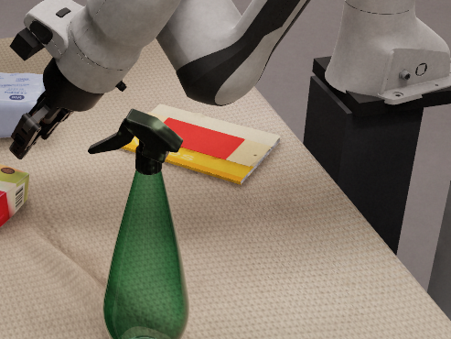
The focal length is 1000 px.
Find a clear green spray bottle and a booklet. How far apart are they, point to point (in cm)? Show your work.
Clear green spray bottle: pixel (151, 336), depth ≈ 108.2 cm
Booklet: pixel (195, 162), depth ≈ 148.5 cm
Offset in the image plane ≈ 21.3 cm
Depth offset = 148.5 - 108.2 = 40.3 cm
Total distance = √(offset in the image plane² + depth offset²) = √(21.3² + 40.3²) = 45.6 cm
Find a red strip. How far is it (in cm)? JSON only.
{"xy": [220, 140], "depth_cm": 153.2}
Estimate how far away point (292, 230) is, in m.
1.352
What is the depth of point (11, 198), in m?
1.369
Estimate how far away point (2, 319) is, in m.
1.204
